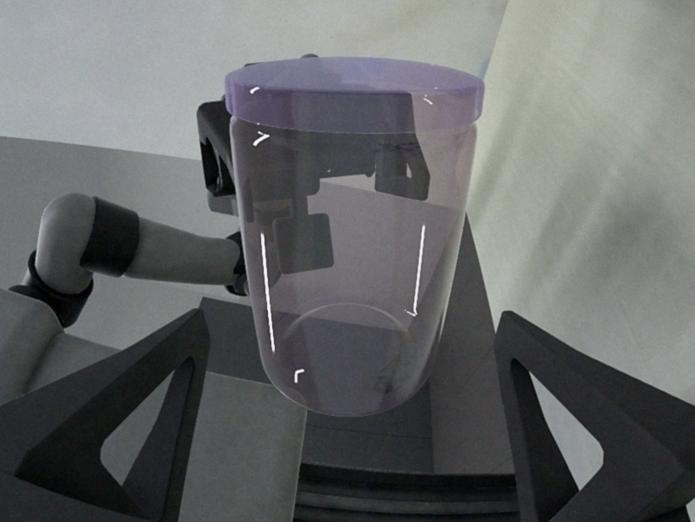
Between the surface at (x=585, y=262) and the surface at (x=626, y=225), how far is it? No need to be exact.
5 cm.
the depth at the surface at (x=585, y=262)? No need to be exact.
27 cm.
Please report the distance between the lens and the surface at (x=626, y=225). No need to be exact.
23 cm.
What's the length of the vector from the surface at (x=197, y=367) to the surface at (x=586, y=432)? No need to be exact.
26 cm.
